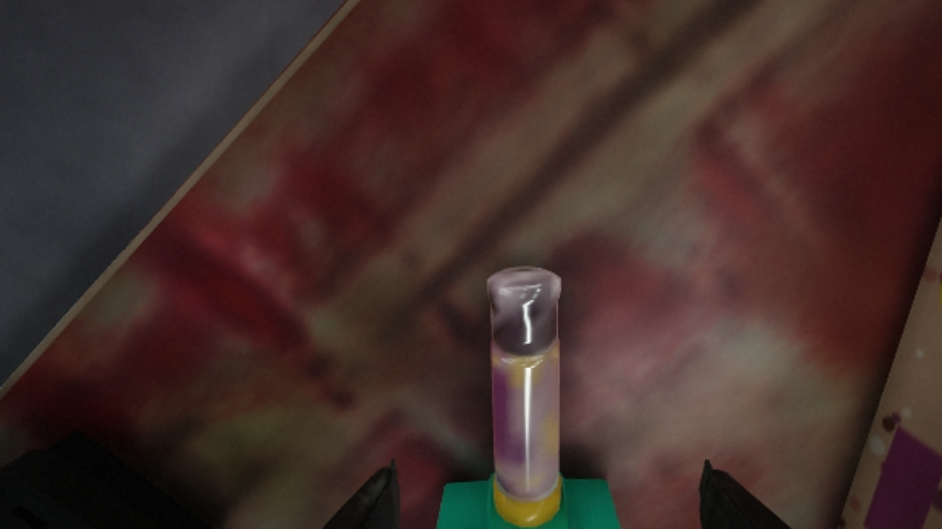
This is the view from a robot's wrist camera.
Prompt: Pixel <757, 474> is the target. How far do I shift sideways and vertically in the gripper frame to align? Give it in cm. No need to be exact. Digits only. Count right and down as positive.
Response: (+8, +4)

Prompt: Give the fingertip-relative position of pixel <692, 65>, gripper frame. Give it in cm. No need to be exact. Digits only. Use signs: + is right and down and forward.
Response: (+4, -10, +6)

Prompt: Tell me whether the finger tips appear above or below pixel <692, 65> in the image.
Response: below

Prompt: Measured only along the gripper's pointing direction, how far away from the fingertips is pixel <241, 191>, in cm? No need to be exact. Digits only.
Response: 5

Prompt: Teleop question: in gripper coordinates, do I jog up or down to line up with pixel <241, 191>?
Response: up

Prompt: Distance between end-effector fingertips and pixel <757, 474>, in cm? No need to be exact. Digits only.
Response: 10

